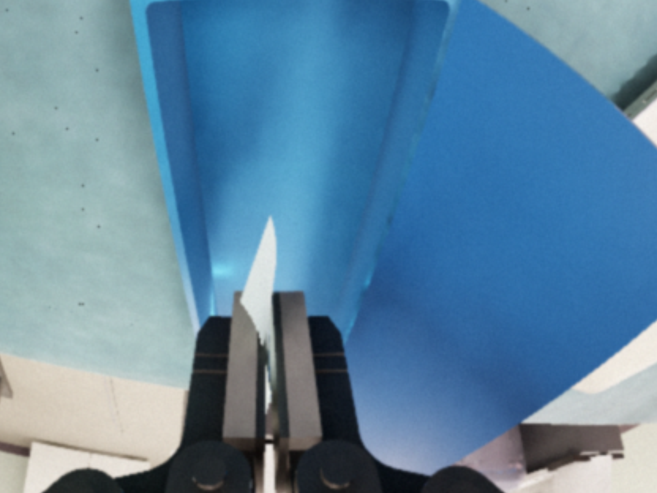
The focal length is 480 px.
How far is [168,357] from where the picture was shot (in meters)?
0.225

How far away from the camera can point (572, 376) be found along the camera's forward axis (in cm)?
7.5

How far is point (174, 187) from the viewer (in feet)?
0.313

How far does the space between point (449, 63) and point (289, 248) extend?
98mm

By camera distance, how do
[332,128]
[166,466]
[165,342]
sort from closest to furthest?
[166,466], [332,128], [165,342]

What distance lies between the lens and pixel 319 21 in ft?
0.324

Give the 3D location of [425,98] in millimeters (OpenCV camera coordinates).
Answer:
(18, -26, 81)

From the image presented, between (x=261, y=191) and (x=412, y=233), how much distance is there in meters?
0.056

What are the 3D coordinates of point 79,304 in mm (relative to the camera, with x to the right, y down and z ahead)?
(-108, 24, 185)

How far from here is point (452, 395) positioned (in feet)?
0.355

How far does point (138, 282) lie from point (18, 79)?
0.094 meters

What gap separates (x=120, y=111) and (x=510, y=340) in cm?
10.8

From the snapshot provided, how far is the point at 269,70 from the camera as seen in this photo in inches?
4.23

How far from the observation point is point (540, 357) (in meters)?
0.080

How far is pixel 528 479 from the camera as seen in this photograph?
1.912ft

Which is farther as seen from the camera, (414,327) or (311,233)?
(311,233)

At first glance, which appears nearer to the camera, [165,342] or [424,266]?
[424,266]
